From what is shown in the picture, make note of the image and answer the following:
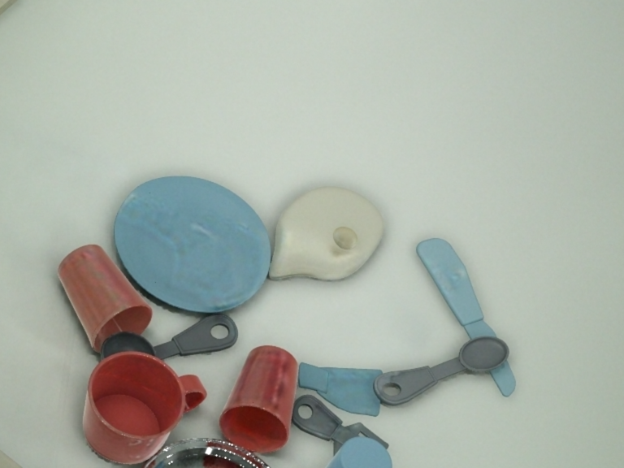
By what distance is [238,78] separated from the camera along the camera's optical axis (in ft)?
6.780

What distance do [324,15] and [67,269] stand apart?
302 mm

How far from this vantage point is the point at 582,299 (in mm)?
2048

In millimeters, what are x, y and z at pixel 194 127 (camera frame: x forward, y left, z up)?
(2035, 75, 68)

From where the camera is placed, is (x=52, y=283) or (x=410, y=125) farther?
(x=410, y=125)

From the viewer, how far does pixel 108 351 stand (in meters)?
1.918

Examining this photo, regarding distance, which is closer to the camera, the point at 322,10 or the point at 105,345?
the point at 105,345

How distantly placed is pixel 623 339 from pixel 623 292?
0.117 feet

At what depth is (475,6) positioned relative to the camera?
84.96 inches

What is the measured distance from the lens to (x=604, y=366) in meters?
2.023

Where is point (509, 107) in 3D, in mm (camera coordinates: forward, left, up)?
(2118, -131, 84)

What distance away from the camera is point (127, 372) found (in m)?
1.891

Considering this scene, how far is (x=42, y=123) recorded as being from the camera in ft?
6.570

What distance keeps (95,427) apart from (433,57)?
0.407 m

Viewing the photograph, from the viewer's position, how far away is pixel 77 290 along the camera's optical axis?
190.9 centimetres

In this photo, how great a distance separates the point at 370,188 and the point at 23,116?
0.228m

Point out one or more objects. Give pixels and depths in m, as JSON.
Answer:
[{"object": "red cup", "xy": [129, 394], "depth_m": 1.906}, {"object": "blue utensil", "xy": [353, 390], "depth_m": 1.956}, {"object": "red tumbler", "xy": [266, 410], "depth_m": 1.883}, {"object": "grey toy spoon", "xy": [491, 355], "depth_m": 1.998}, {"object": "grey utensil", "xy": [195, 340], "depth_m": 1.942}, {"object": "blue plate", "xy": [204, 262], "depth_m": 1.976}]

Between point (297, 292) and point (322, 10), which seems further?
point (322, 10)
